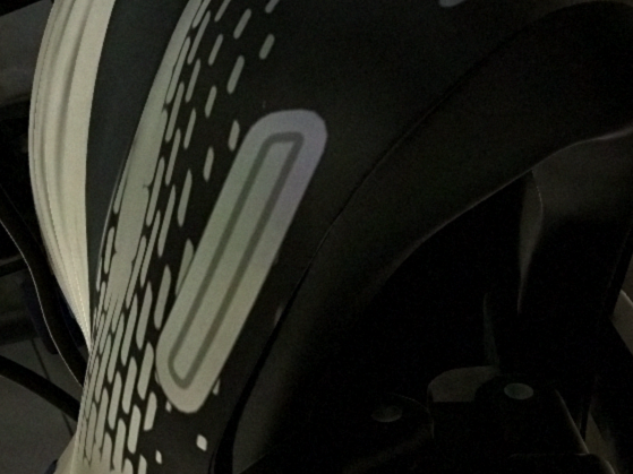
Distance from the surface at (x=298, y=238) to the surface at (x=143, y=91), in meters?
0.050
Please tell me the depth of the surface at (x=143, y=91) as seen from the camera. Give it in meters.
0.148
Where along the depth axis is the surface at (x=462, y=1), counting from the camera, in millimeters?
110
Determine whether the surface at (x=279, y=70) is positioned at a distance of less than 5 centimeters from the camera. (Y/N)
N
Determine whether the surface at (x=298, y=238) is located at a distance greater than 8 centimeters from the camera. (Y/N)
Y
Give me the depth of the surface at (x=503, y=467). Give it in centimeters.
9.8
